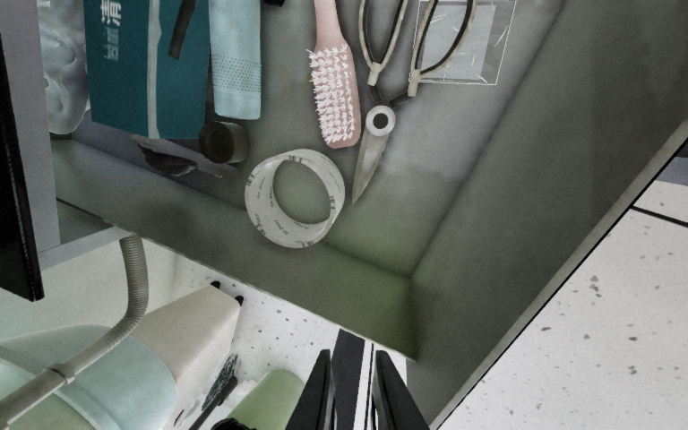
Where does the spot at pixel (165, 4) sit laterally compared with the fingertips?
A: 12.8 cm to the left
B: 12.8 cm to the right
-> A
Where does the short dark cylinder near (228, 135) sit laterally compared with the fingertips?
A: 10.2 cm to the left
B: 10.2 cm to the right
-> A
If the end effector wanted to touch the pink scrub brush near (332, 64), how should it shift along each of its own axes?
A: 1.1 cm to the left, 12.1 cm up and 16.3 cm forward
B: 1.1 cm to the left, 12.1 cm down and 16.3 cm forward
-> A
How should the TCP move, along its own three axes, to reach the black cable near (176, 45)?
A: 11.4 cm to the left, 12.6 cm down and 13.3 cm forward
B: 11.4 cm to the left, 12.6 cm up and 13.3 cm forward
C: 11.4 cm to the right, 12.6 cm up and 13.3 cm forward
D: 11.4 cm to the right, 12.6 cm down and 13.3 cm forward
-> B
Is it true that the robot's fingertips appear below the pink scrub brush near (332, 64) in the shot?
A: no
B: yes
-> B
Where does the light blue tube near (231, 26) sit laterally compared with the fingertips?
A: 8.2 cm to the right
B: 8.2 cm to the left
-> B
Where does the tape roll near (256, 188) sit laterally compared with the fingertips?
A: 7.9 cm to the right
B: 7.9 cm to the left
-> B
